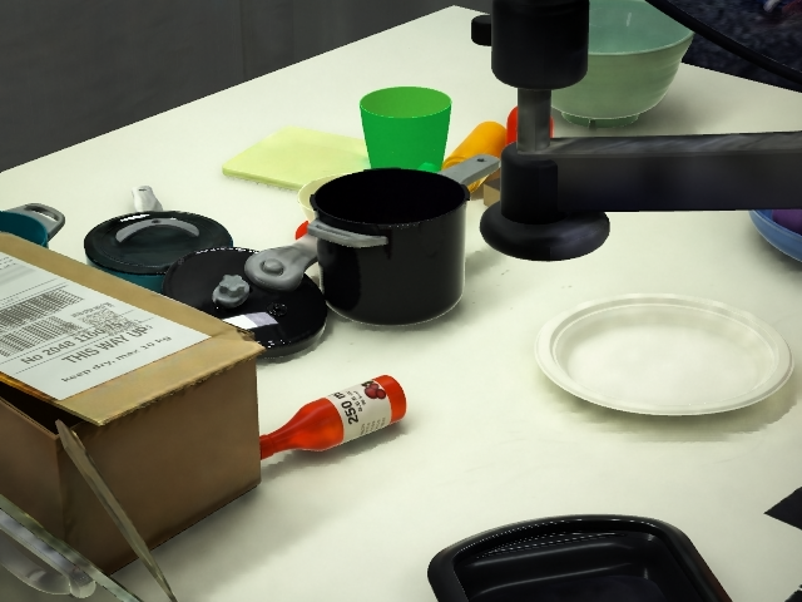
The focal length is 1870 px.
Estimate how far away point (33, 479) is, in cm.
105.9
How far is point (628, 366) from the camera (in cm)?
130.6
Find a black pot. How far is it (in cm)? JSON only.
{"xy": [371, 230], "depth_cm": 132.8}
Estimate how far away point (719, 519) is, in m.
1.136
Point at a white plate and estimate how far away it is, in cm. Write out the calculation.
Location: (592, 348)
Opposite edges: (535, 354), (794, 354)
Size in the image = 794 - 535 = 259 px
Real size ≈ 17.8 cm
Depth = focal length · real size / size in the image = 1870 · 17.8 / 259 = 128.5 cm
